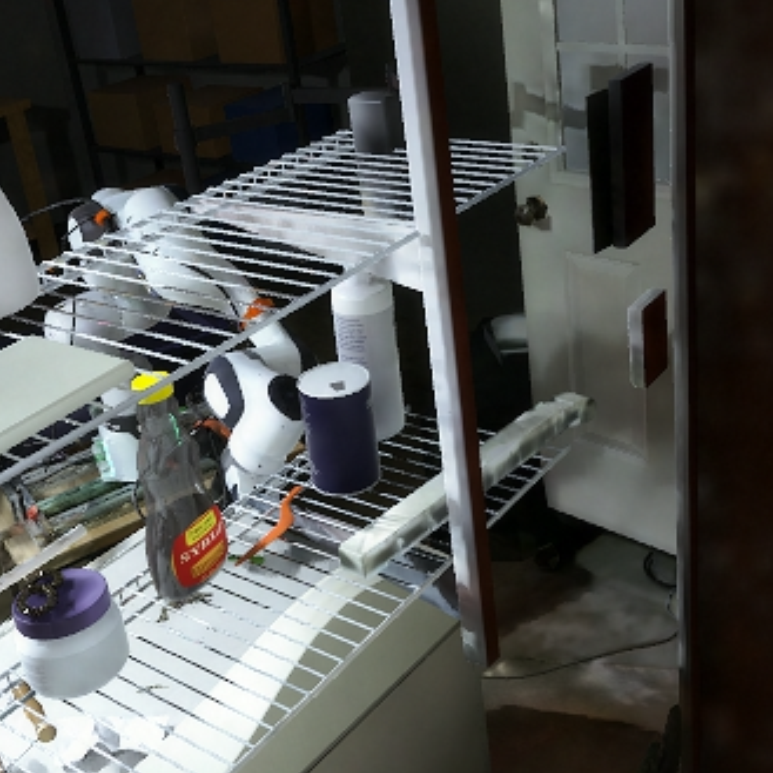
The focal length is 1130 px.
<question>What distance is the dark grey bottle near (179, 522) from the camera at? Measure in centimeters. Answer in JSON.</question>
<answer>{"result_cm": 116.2}</answer>
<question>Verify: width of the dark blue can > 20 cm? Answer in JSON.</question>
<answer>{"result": false}</answer>
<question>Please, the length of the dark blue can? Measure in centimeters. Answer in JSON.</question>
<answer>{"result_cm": 15.9}</answer>
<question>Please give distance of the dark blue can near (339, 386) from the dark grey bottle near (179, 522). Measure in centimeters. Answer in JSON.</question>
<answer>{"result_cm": 25.4}</answer>
